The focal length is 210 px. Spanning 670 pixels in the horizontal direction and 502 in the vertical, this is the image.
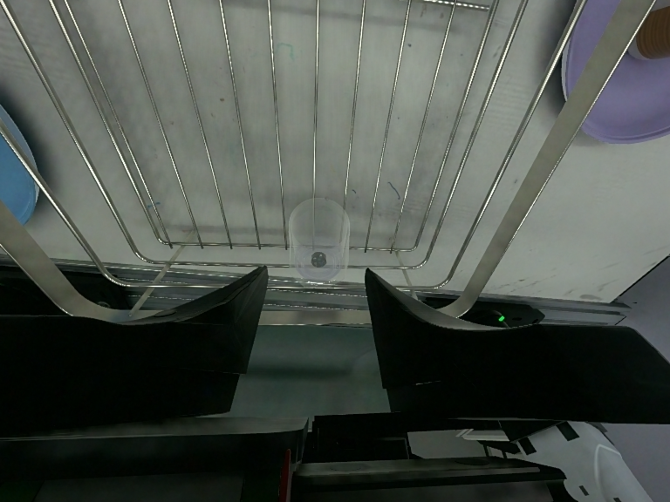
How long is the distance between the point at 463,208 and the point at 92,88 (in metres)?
0.341

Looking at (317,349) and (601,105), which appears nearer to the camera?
(601,105)

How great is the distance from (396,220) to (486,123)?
0.120m

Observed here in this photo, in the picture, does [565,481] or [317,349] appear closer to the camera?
[565,481]

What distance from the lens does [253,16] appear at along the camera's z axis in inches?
5.90

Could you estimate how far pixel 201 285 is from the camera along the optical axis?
0.592ft

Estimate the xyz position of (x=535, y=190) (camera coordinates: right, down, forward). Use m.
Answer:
(0.116, -0.035, 0.120)

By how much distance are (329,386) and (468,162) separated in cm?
46.6

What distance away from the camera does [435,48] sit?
6.50 inches

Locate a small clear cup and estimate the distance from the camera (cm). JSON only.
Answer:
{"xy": [313, 236], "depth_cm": 15.1}

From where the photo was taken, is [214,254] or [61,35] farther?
[214,254]

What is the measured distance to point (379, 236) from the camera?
257mm

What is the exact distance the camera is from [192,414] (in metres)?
0.071

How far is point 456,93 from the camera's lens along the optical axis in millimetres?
182

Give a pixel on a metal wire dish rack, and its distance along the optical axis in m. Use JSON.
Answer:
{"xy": [57, 285], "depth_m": 0.140}

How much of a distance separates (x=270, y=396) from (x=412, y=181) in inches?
19.78

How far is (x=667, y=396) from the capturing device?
31 mm

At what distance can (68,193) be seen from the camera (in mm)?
208

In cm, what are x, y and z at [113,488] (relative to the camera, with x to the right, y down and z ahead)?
(-2.2, 2.4, 2.1)
